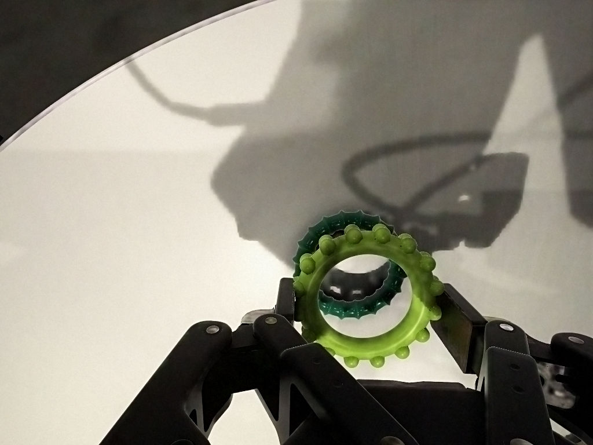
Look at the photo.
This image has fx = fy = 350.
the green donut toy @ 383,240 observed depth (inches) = 5.6
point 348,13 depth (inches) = 6.5
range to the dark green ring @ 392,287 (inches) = 7.4
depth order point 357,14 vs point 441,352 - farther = point 441,352
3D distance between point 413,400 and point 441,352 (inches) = 5.6
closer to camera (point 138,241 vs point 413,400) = point 413,400
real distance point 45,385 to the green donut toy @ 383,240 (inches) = 9.2
